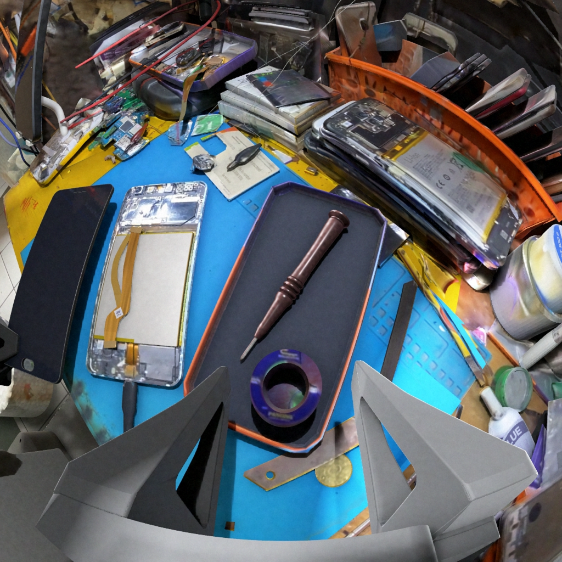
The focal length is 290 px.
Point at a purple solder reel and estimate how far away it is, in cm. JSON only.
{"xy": [283, 386], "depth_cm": 16.4}
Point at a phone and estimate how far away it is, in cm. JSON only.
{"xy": [412, 209], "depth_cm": 18.2}
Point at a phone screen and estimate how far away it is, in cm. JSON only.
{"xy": [44, 317], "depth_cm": 16.1}
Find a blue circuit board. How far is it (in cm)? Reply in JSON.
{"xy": [124, 133], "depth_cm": 25.3}
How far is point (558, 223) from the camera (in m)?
0.22
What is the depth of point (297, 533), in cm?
13.4
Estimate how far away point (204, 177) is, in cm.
23.3
